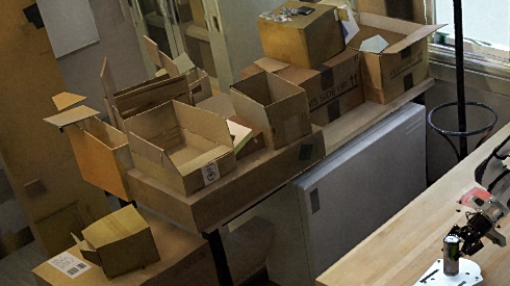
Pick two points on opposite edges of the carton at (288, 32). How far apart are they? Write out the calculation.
Actual span ≈ 39.6 cm
Opposite edges: (258, 29), (345, 40)
Apparent span = √((345 - 258)² + (40 - 29)²) = 88 px
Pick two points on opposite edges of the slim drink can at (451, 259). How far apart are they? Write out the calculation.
Actual span ≈ 13.9 cm
Opposite edges: (451, 235), (451, 276)
Apparent span = 276 - 235 = 41 px
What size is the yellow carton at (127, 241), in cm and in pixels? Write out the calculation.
Actual span ≈ 25.5 cm
Opposite edges: (87, 260), (150, 231)
Apparent span = √((150 - 87)² + (260 - 231)²) = 69 px
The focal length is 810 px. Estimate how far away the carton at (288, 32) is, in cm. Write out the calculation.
Distance from the camera = focal length × actual span / apparent span = 810 × 39.6 / 88 = 364.5 cm
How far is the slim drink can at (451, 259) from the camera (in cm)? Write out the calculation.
Distance from the camera = focal length × actual span / apparent span = 810 × 13.9 / 41 = 274.6 cm
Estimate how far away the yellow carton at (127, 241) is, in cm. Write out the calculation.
Distance from the camera = focal length × actual span / apparent span = 810 × 25.5 / 69 = 299.3 cm
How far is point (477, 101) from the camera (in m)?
3.917
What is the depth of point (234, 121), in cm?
336.4
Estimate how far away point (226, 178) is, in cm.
314.7
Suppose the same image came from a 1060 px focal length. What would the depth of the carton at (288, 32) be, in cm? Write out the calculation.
Distance from the camera = focal length × actual span / apparent span = 1060 × 39.6 / 88 = 477.0 cm
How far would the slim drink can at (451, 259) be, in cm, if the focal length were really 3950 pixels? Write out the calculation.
Distance from the camera = focal length × actual span / apparent span = 3950 × 13.9 / 41 = 1339.1 cm
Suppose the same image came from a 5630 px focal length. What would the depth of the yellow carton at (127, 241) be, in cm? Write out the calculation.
Distance from the camera = focal length × actual span / apparent span = 5630 × 25.5 / 69 = 2080.7 cm
